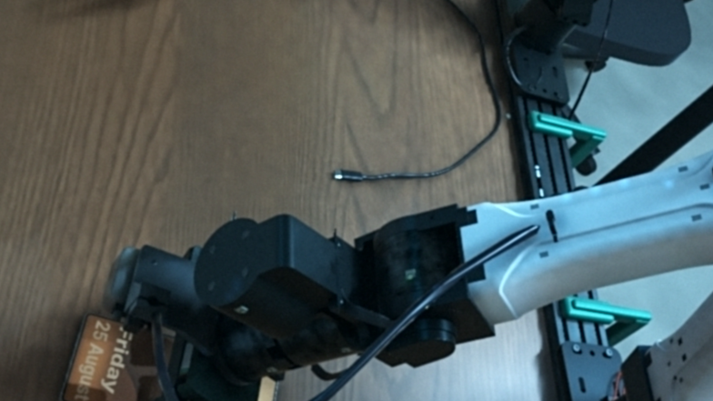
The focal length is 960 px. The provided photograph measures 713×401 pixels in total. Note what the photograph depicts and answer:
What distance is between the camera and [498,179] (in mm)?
1043

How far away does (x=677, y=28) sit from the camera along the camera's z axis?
2.080 m

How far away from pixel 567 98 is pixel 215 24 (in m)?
0.414

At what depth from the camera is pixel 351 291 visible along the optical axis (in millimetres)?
590

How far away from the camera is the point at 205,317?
64.8 centimetres

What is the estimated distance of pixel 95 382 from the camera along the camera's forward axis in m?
0.727

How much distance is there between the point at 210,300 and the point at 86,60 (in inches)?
16.24

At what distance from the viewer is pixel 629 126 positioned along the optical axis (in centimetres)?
247.2

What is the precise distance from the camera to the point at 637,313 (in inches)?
38.39

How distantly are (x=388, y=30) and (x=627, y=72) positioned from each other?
165.9 centimetres

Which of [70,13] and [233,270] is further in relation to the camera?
[70,13]

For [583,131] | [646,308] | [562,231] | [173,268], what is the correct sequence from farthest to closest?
[646,308], [583,131], [173,268], [562,231]

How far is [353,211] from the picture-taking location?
93.3cm

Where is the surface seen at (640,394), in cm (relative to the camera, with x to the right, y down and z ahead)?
(23.0, 15.7, 77.4)

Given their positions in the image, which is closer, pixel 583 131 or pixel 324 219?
pixel 324 219

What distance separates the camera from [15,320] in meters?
0.736

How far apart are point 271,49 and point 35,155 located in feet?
0.933

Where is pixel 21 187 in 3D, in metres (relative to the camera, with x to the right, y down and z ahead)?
(-0.276, -0.010, 0.797)

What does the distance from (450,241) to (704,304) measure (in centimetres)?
21.7

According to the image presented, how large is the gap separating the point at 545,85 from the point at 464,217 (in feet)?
1.877

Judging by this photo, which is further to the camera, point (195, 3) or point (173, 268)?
point (195, 3)

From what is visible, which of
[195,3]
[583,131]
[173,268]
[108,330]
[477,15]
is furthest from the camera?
[477,15]

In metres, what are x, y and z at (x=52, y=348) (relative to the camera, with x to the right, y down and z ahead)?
(-0.232, 0.113, 0.737)
